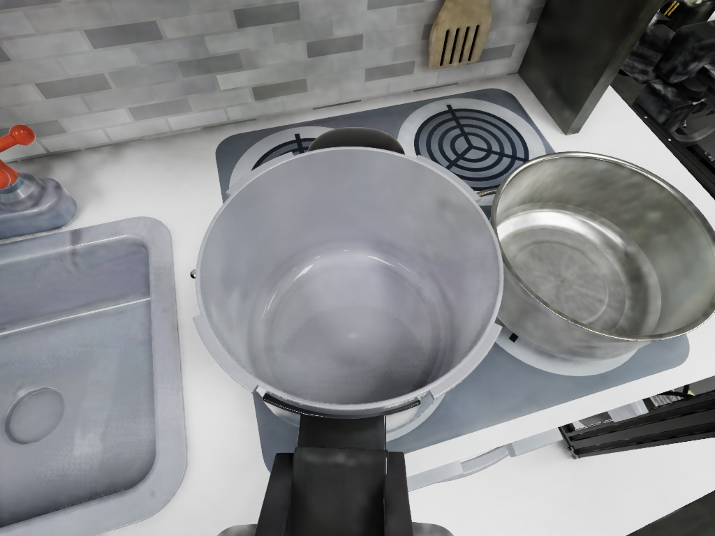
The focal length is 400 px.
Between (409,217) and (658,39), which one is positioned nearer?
(409,217)

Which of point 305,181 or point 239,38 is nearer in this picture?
point 305,181

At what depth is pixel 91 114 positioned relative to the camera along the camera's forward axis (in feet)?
0.956

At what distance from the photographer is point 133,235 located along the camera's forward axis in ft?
0.897

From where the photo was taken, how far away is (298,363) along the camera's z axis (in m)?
0.222

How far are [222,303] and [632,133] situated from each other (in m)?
0.351

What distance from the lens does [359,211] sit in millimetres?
228

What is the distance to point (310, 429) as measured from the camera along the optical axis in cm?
13.4

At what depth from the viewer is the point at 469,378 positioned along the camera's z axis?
0.757 ft

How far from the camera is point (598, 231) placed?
0.915ft

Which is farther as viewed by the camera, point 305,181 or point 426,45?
point 426,45

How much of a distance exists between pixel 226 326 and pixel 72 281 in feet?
0.622

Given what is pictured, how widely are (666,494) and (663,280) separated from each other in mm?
644

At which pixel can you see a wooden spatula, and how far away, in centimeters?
(452, 31), 30.1 centimeters

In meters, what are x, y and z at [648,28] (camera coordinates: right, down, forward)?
(0.283, -0.233, 0.392)

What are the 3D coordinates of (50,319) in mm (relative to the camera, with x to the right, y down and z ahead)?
(-242, 41, 318)

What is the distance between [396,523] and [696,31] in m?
0.482

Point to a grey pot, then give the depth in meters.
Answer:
(390, 301), 0.242 meters

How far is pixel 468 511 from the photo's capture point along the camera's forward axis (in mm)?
648
